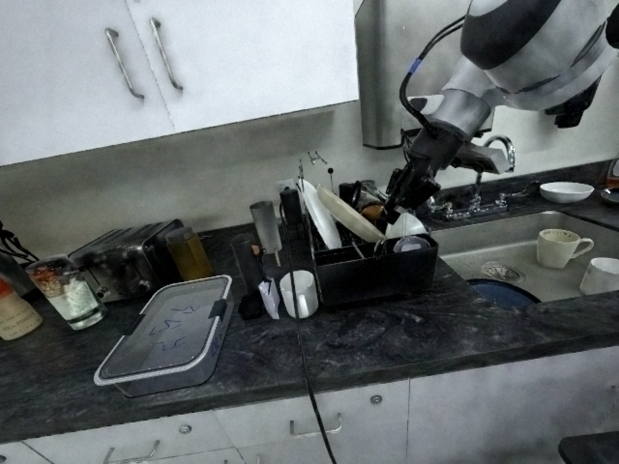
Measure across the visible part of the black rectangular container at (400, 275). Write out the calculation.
True size ≈ 25.3 cm
Edge pixels: (318, 279), (437, 258)
Apparent size = √((437 − 318)² + (279 − 258)²) = 121 px
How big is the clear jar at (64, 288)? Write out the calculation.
True size ≈ 22.0 cm
Edge pixels: (43, 259), (92, 324)
Apparent size = √((92 − 43)² + (324 − 259)²) = 81 px
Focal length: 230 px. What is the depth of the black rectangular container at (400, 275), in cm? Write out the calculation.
Depth = focal length × true size / apparent size = 230 × 25.3 / 121 = 48.1 cm
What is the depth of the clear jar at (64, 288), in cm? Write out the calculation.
Depth = focal length × true size / apparent size = 230 × 22.0 / 81 = 62.5 cm
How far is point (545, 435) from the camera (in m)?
0.571
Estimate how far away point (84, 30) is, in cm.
41.3
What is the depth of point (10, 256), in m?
0.812
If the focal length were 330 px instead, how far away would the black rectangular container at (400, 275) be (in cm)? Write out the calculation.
Depth = focal length × true size / apparent size = 330 × 25.3 / 121 = 69.0 cm
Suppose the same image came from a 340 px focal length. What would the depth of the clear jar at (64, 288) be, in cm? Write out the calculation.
Depth = focal length × true size / apparent size = 340 × 22.0 / 81 = 92.3 cm
